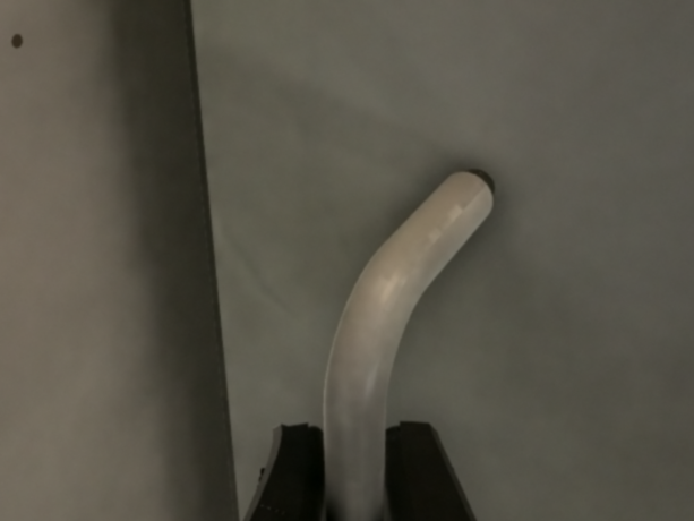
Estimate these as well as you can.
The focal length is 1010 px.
How far does the point at column 179, row 100 lie from the point of view of this shot? Use cm. Number only. 16.0
depth of the point at column 351, row 453
Use cm. Number only. 9.6
How far back from the lens is the point at column 467, row 389? Use cm. Number only. 12.8
What depth would a depth sensor at the camera report for the point at column 651, row 338? Use cm. Number only. 11.1
What's the depth to the point at column 479, row 54? Use cm. Number only. 10.5
